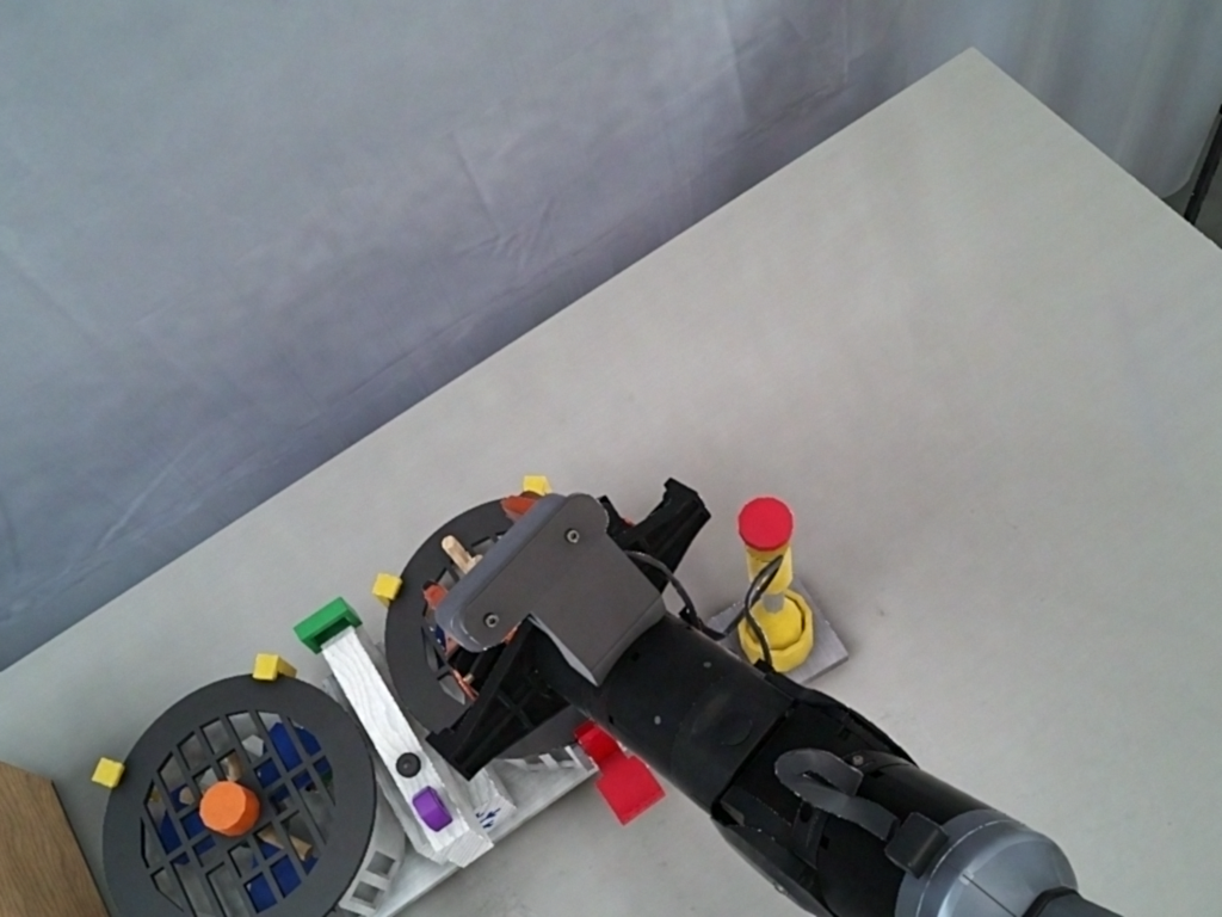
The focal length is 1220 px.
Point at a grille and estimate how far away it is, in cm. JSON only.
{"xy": [229, 830], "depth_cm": 62.0}
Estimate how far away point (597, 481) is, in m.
0.813
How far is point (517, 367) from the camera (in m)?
0.863
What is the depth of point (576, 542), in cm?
47.3
